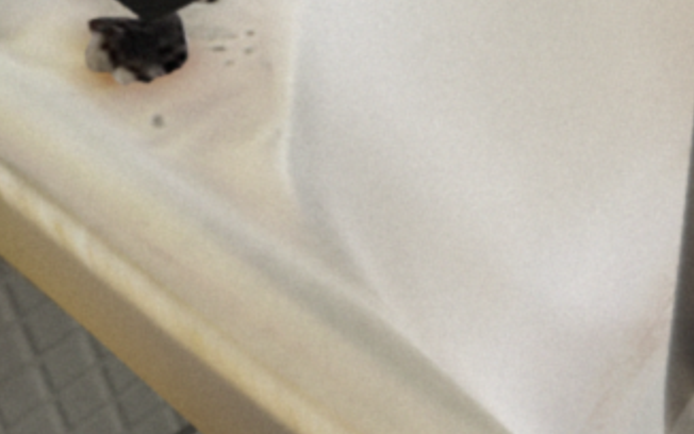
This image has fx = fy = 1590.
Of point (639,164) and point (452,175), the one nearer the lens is point (452,175).
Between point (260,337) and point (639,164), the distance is 31.8 cm.
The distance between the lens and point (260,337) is 34.5 cm.
